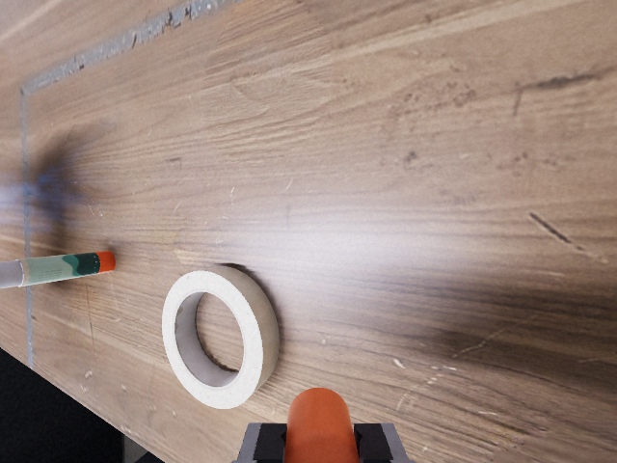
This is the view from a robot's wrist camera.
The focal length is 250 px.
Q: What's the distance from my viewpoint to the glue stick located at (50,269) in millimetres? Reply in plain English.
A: 253 mm, roughly.
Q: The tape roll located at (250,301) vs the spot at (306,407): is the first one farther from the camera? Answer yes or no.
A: yes
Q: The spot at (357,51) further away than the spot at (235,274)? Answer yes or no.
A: no
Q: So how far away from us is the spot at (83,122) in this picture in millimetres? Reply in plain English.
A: Depth: 325 mm.
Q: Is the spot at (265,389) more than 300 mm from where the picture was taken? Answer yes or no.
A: no
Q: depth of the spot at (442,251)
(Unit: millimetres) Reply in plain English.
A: Somewhere near 153 mm.
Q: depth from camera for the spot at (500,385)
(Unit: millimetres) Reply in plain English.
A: Somewhere near 143 mm.
